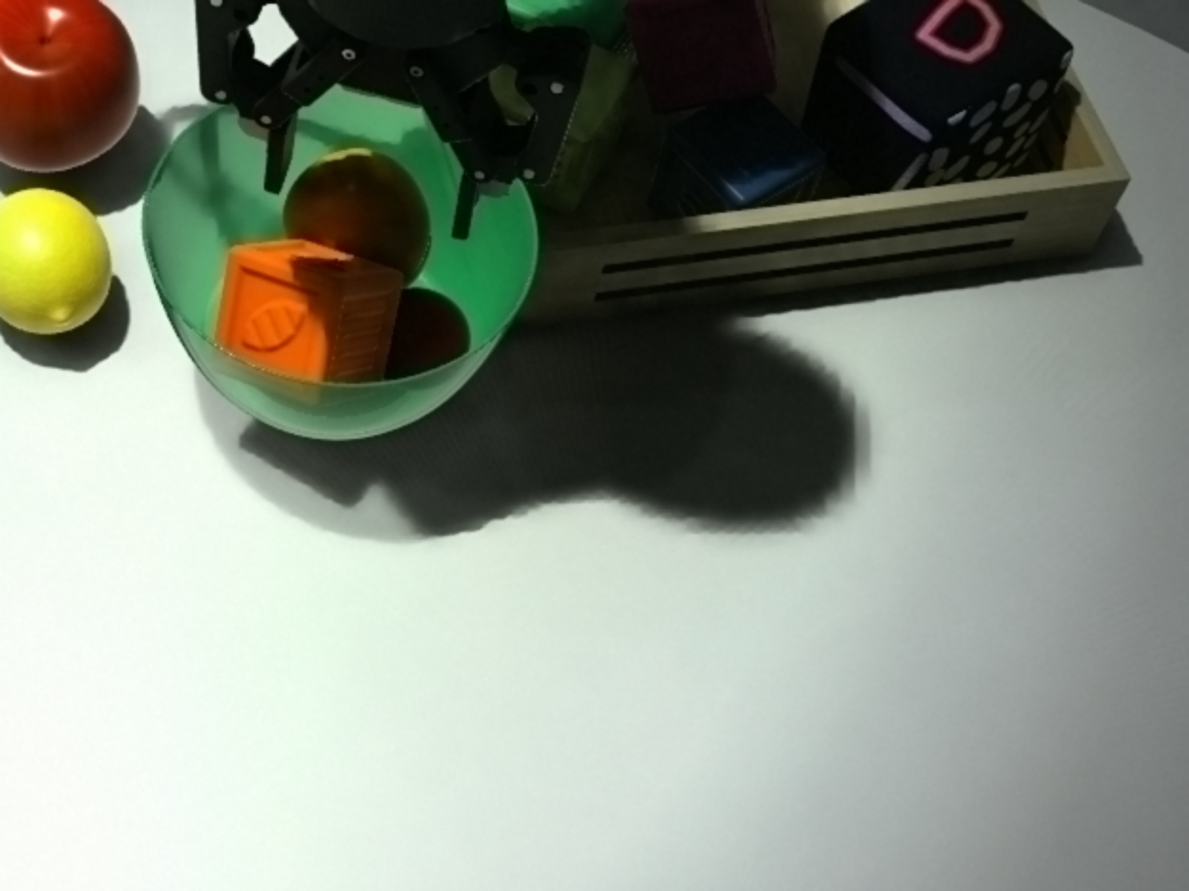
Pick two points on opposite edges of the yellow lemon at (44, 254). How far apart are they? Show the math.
Real span ≈ 5.8 cm
Opposite edges: (44, 188), (44, 333)
Apparent span = 333 − 188 = 145 px
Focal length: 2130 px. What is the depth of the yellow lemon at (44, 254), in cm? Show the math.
Distance from the camera = focal length × real span ÷ apparent span = 2130 × 5.8 ÷ 145 = 85.2 cm
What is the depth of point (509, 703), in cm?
80.4
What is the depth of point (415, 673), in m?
0.806
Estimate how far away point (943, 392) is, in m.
0.909
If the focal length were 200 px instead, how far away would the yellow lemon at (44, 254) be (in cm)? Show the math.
Distance from the camera = focal length × real span ÷ apparent span = 200 × 5.8 ÷ 145 = 8.0 cm
